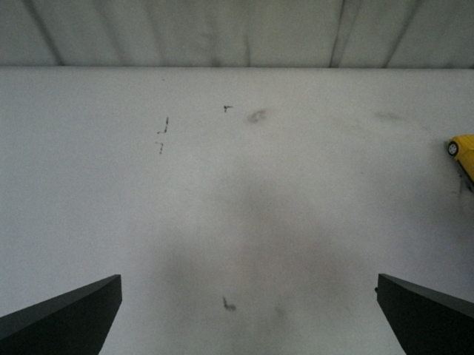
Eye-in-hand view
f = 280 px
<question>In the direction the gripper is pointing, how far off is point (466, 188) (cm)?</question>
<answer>21.3 cm</answer>
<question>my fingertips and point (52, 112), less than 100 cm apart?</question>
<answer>yes</answer>
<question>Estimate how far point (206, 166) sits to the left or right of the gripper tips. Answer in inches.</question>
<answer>left 1.5 in</answer>
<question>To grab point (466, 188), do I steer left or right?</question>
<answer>right</answer>
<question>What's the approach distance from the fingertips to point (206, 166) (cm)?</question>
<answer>23.7 cm</answer>
